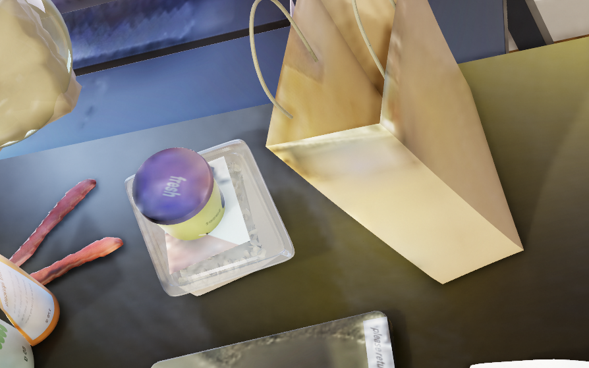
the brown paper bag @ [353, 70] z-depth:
1.82 metres
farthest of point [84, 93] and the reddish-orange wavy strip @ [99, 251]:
point [84, 93]
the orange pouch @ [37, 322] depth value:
1.91 metres
